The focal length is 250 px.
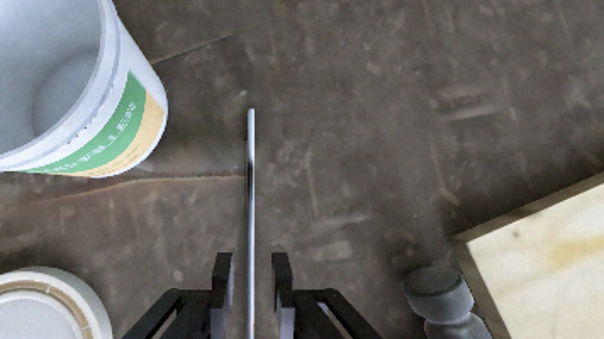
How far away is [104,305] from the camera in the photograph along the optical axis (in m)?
0.152

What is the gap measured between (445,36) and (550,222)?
0.153 metres

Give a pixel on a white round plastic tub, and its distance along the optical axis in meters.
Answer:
(60,75), 0.157 meters

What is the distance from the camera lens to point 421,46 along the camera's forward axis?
22.7cm

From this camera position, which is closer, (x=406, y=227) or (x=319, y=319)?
(x=319, y=319)

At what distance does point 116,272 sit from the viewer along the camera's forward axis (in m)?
0.156

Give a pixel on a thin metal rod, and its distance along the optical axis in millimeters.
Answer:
(251,236), 176 millimeters

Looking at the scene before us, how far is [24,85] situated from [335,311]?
23.9 cm

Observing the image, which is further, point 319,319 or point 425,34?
point 425,34

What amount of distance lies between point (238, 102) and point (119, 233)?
0.131 m

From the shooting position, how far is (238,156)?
0.185m

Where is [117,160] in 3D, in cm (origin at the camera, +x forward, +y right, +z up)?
(14.0, -11.9, 0.6)

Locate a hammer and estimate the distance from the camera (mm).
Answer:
(436, 290), 171 mm

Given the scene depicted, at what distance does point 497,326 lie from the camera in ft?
0.658

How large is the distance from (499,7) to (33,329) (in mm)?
422

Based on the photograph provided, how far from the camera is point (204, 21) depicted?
0.627ft

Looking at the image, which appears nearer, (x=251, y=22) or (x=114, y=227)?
(x=114, y=227)

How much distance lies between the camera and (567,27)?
25.6cm

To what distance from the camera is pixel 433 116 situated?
22.2 cm

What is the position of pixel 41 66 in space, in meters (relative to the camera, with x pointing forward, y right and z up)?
(0.149, -0.192, 0.075)
